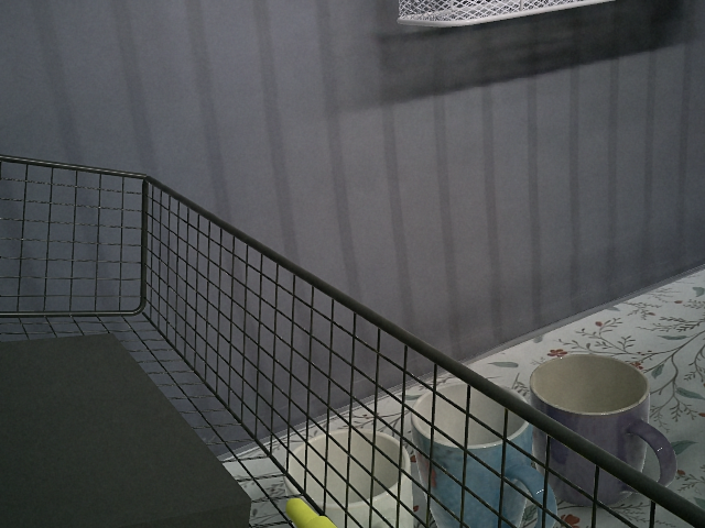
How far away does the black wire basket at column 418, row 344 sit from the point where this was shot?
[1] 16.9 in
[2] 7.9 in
[2]
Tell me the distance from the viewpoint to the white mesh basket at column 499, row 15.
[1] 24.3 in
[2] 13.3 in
[1]
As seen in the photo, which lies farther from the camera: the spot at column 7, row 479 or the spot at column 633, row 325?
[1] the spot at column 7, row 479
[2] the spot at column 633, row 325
[2]
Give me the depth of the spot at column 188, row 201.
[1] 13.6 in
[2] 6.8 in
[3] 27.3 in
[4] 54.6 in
[1]
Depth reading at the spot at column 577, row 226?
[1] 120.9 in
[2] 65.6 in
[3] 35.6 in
[3]
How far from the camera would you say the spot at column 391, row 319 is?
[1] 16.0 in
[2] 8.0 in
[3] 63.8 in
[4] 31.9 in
[4]
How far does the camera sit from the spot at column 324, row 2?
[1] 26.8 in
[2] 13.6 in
[1]
